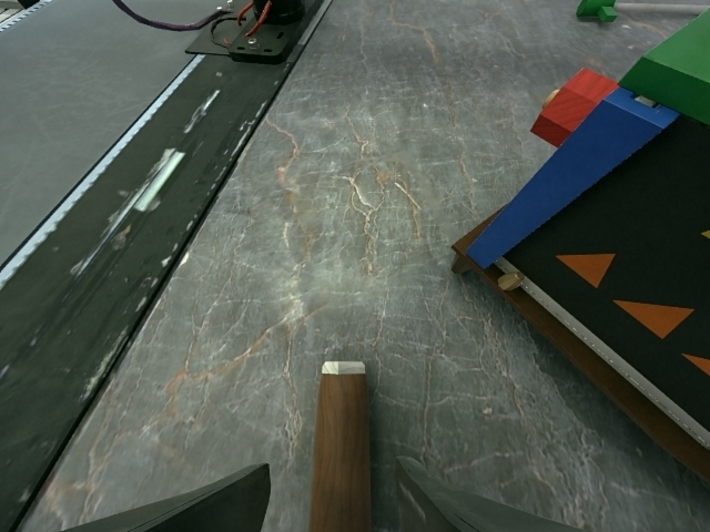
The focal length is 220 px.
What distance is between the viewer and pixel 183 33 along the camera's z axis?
1.027 ft

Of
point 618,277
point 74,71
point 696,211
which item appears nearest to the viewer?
point 696,211

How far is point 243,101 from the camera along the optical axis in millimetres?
244

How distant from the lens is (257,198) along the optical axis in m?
0.194

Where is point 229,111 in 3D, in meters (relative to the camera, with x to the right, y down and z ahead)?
(-0.134, -0.165, 0.238)

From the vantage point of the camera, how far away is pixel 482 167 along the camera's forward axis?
7.73 inches

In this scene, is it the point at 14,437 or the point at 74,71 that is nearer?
the point at 14,437

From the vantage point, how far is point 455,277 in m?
0.158

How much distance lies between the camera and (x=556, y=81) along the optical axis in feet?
0.783

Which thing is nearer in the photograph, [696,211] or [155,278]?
[696,211]

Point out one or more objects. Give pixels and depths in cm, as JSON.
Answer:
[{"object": "rod", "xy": [585, 8], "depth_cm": 27.5}, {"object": "handle", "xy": [332, 463], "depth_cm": 9.8}]

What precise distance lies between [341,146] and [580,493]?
0.279m

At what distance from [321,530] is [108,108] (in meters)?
0.421

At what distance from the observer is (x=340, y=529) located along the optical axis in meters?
0.090

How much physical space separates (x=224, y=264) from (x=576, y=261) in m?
0.204

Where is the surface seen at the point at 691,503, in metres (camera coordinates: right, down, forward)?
(0.162, 0.115, 0.108)

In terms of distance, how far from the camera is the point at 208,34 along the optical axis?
0.303 metres

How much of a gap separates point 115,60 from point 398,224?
435 millimetres
